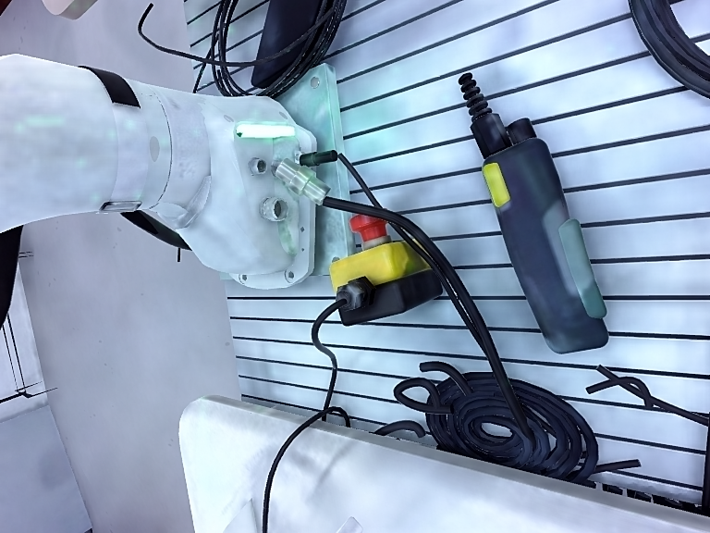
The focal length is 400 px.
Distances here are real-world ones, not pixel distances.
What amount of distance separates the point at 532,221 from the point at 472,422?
0.205 metres

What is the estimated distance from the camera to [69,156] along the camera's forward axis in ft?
0.861

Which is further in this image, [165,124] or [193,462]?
[193,462]

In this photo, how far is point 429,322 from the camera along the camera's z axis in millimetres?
415

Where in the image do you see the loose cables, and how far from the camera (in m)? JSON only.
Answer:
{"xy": [257, 63], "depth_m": 0.406}

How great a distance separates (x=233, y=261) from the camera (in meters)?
0.414

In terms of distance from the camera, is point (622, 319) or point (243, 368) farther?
point (243, 368)

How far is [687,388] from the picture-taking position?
0.303 metres

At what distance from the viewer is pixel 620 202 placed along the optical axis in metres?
0.310

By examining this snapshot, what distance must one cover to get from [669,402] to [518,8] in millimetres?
337

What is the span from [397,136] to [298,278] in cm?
18.5

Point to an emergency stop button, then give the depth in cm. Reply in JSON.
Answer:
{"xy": [385, 278], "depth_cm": 33.7}

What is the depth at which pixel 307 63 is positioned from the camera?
16.48 inches

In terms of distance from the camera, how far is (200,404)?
0.572 metres

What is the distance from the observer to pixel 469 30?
13.94 inches

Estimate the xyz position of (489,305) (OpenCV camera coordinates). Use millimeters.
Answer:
(127, 37, 377)

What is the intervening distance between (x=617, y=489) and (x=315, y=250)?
14.08 inches

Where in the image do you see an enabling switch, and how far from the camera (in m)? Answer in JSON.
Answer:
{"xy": [554, 300], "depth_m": 0.308}

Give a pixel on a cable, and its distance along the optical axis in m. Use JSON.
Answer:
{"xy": [269, 480], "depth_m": 0.415}

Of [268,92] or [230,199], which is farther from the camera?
[268,92]

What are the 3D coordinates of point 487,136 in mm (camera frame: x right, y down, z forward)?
(109, -107, 327)
